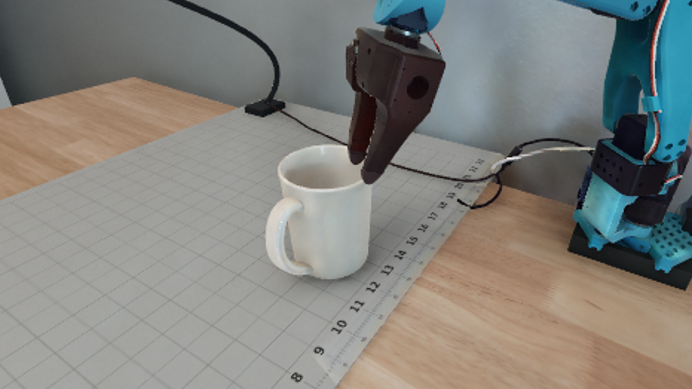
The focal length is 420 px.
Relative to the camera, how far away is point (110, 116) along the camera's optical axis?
2.412 ft

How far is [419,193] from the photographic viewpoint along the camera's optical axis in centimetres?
49.8

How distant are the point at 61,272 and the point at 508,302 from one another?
1.295 feet

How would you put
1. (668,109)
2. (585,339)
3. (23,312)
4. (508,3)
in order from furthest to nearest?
(508,3), (23,312), (585,339), (668,109)

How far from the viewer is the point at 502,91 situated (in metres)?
0.567

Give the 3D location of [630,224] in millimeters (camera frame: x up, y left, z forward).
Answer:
(-28, -259, 366)

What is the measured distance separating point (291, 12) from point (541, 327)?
0.657m

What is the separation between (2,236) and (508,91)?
0.605 meters

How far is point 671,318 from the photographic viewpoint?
0.330 meters

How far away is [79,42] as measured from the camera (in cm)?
135.7

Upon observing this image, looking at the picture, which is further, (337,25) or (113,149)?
(337,25)

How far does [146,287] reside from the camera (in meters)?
0.380

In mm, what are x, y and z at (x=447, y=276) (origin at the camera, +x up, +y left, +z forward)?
(-75, -94, 381)

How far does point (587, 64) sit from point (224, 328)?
0.489 m

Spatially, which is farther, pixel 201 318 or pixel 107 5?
pixel 107 5

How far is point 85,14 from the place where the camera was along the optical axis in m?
1.257

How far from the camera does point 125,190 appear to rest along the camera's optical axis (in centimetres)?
51.9
